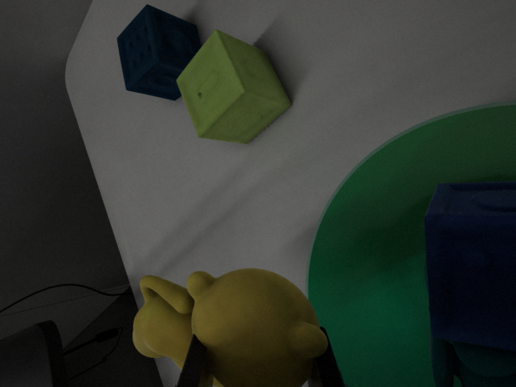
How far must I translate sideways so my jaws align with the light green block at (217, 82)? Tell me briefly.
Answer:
Approximately 29 millimeters to the left.
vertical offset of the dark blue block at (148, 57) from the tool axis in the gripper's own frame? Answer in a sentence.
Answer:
Move 134 millimeters up.
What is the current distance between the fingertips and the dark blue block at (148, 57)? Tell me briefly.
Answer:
My estimate: 261 millimeters.
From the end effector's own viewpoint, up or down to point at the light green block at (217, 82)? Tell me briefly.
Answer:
Up in the wrist-cam view.
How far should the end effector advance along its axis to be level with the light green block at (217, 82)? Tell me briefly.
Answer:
About 141 millimeters.
